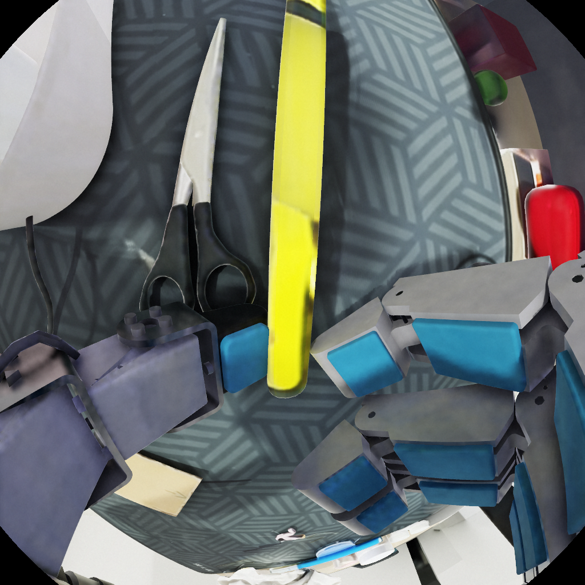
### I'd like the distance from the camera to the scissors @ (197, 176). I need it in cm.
Its depth is about 9 cm.

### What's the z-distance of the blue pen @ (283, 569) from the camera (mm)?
The camera is 196 mm from the blue pen @ (283, 569).

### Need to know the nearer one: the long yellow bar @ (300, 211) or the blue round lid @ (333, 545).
The long yellow bar sits closer.

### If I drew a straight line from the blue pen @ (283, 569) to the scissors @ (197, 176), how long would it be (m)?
It's about 0.42 m.

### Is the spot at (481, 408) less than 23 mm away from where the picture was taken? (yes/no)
No

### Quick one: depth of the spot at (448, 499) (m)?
The spot at (448, 499) sits about 0.06 m away.

